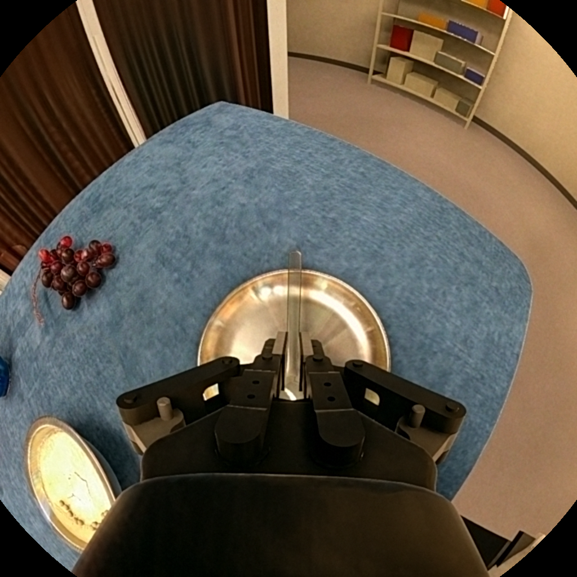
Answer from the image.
the metal bowl @ x=51, y=424 range from camera:
11.3 centimeters.
the spot at pixel x=77, y=360 distance from the metal bowl @ x=51, y=424:
7.4 centimeters.
the spot at pixel x=214, y=218 depth from viewpoint:
23.6 centimeters.
the dark red grapes @ x=70, y=282 depth (from camera):
18.4 centimeters.
the spot at pixel x=102, y=461 to the dark red grapes @ x=70, y=282 straight line:
17.5 centimeters.
